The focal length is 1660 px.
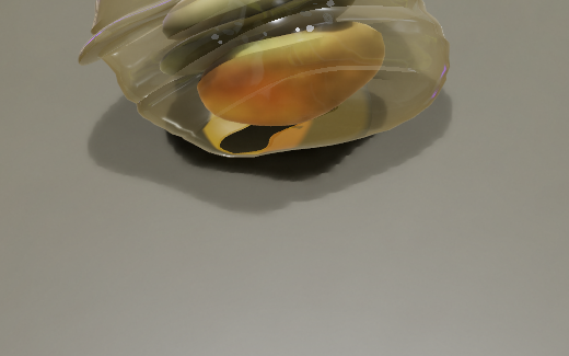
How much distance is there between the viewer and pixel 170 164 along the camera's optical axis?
0.748 ft

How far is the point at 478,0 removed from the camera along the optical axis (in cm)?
24.8

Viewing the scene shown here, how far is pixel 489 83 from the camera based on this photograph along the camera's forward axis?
236 millimetres

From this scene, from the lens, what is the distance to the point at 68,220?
0.222 meters

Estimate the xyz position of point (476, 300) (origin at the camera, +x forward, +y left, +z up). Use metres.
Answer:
(0.209, -0.024, -0.015)

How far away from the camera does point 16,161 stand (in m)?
0.230

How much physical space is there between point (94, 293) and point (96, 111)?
33 millimetres

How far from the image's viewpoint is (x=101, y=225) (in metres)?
0.221

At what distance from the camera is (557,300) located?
20.8 cm

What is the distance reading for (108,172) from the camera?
22.8 centimetres

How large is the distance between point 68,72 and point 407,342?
69 mm

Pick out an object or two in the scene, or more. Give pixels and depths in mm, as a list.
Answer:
- clear packet (198,12): 215 mm

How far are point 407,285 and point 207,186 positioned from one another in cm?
3.2

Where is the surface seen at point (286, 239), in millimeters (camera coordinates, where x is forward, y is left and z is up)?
(218, 0, -8)
